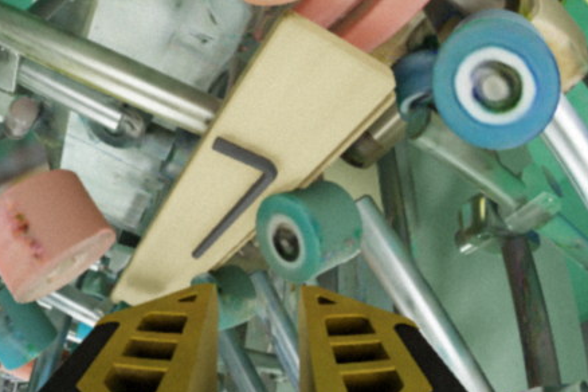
> Left or right of the claw is the surface at (211, 176)?
Left
> distance left right from fingers to the surface at (293, 83) in centimeters?
Right by 1.4 cm
> For alignment with the black hex key @ (255, 188), what lateral step should the arm take in centimeters?
Left by 0.3 cm
